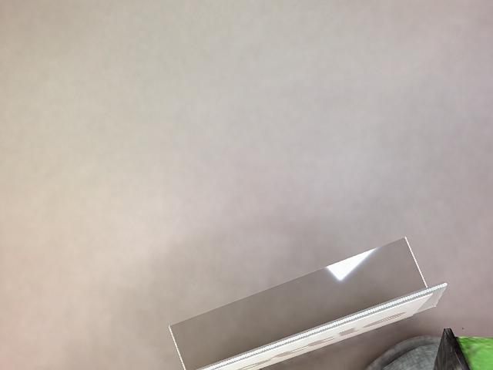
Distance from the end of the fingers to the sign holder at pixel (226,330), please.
around 6.3 inches

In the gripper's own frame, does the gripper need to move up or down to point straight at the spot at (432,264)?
down

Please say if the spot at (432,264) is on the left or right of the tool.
right

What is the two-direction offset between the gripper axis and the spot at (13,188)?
4.5 inches left, then 2.2 inches down

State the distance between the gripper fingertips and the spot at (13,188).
around 8.5 inches

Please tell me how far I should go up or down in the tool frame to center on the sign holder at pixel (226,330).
4.1 inches down

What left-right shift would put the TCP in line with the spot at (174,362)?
1.0 inches left

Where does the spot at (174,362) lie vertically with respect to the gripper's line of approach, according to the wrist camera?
4.8 inches down

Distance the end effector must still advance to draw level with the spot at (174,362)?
around 4.6 inches

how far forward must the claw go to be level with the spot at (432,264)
around 4.8 inches

